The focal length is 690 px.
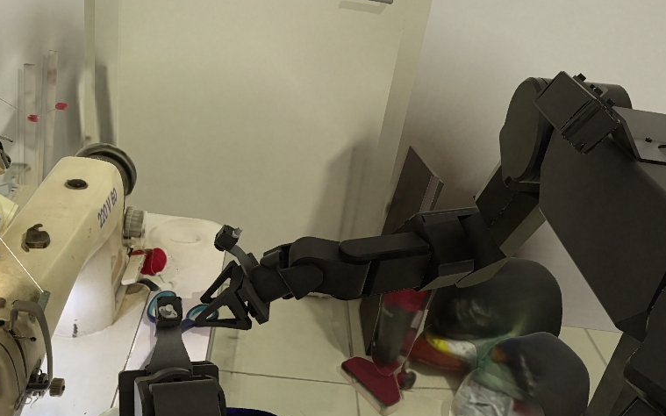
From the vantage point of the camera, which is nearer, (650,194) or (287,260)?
(650,194)

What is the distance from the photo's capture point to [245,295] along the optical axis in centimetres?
93.9

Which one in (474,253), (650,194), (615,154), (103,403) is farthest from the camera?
(474,253)

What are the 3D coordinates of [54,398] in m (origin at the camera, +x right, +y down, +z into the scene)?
(-0.344, 0.235, 0.835)

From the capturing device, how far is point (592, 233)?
0.616 meters

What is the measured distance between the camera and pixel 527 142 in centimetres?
77.6

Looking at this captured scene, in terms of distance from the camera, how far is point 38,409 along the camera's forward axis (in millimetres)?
814

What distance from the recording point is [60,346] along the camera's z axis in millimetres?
918

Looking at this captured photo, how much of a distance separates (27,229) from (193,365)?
0.238m

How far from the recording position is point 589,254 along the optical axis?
24.28 inches

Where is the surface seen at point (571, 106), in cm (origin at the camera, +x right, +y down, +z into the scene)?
(19.0, -8.0, 55.8)

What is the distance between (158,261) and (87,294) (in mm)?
138

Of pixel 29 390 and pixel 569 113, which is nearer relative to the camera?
pixel 569 113

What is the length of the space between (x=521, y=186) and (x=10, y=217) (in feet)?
1.931

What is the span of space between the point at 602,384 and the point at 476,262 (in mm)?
314

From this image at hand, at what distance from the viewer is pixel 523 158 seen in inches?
30.90

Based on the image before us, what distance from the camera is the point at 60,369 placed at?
879 millimetres
